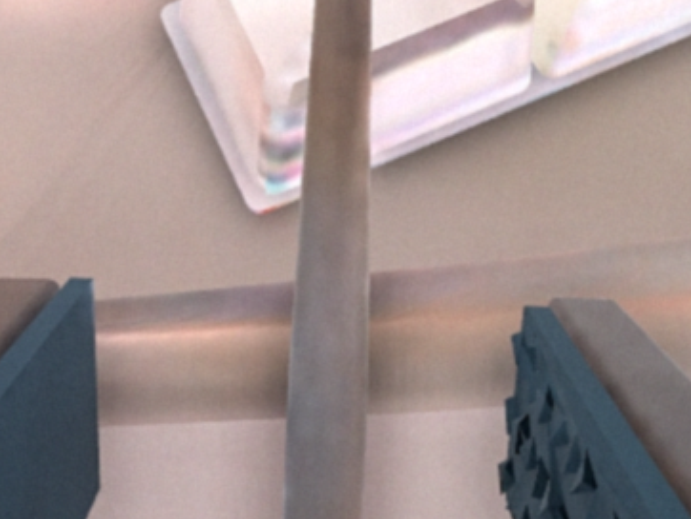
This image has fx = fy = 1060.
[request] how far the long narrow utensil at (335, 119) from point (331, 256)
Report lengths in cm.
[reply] 1.4 centimeters
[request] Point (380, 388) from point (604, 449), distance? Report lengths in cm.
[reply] 4.3 centimeters
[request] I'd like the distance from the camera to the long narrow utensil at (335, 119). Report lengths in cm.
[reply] 10.3 centimeters
